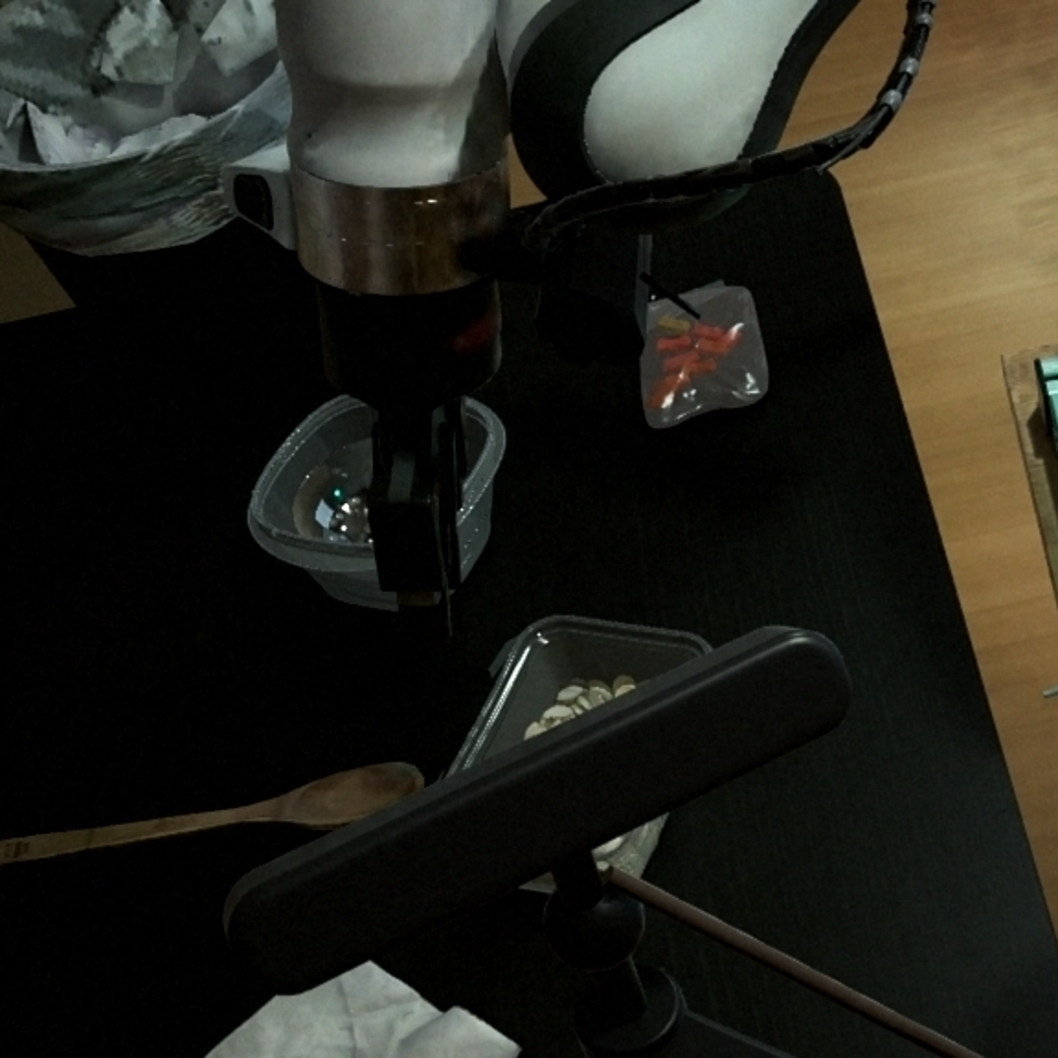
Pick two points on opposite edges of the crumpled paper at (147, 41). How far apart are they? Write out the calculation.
Physical size: about 5.0 cm
Opposite edges: (106, 36), (176, 46)
Size in the image = sqrt((176 - 106)^2 + (46 - 36)^2) = 71 px
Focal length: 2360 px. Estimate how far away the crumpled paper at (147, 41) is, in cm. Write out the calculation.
Depth = focal length * physical size / size in the image = 2360 * 5.0 / 71 = 166.2 cm
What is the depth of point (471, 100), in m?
0.930
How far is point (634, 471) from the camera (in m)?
1.685
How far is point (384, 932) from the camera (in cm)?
59.5
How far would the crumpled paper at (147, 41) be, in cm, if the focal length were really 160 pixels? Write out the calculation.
Depth = focal length * physical size / size in the image = 160 * 5.0 / 71 = 11.3 cm
